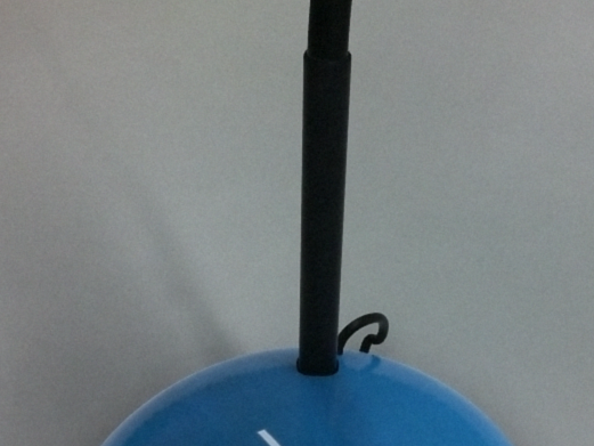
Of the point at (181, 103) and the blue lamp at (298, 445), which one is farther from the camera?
It would be the point at (181, 103).
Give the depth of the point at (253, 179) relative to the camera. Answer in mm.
427 millimeters.
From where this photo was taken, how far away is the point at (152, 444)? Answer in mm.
254 millimeters or so.
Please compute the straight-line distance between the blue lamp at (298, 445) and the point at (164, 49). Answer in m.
About 0.369 meters, straight-line.
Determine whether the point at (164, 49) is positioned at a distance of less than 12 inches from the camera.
no
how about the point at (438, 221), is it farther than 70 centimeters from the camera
no
